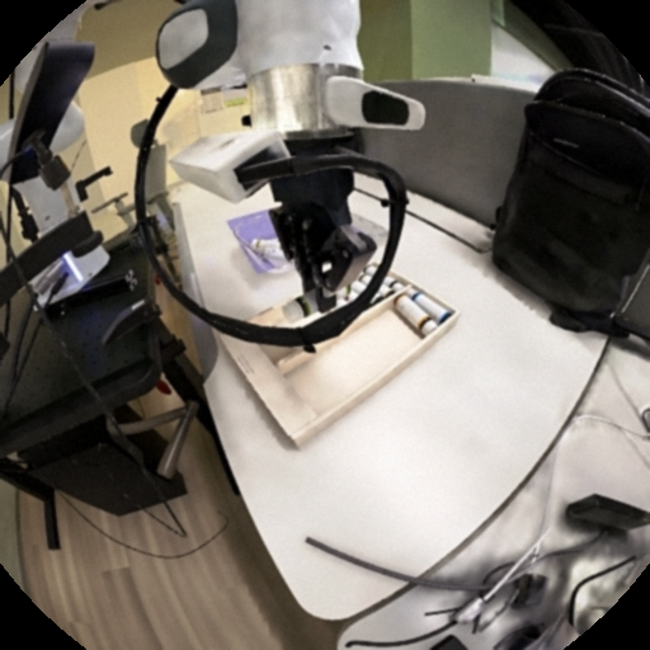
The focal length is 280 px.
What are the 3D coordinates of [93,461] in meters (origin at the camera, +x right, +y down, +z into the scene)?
(-0.614, 0.362, 0.489)

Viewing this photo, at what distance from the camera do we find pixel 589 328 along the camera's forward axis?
1.104 ft

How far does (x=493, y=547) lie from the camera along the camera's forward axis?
16.7 cm

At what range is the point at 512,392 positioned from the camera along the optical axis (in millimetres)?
290

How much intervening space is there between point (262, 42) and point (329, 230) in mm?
155

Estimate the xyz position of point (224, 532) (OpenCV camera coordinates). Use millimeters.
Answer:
(-344, 708, 717)

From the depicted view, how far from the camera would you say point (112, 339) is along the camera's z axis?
0.330m

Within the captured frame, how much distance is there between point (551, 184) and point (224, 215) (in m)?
0.830

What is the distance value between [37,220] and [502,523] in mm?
839

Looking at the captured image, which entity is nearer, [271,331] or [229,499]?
[271,331]

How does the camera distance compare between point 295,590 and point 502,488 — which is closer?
point 295,590

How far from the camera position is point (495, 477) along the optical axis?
21.9 centimetres

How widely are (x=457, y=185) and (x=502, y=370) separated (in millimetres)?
618

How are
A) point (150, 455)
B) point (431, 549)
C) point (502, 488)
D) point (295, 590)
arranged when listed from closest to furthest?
point (295, 590)
point (431, 549)
point (502, 488)
point (150, 455)

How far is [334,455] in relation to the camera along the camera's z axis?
25.7cm

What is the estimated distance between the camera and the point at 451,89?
518mm

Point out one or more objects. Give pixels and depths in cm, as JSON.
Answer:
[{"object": "black slab", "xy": [577, 507], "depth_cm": 15.7}, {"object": "black backpack", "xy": [570, 226], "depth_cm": 32.7}, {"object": "white plug", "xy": [472, 602], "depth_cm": 12.4}]

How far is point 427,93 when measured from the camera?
0.590m
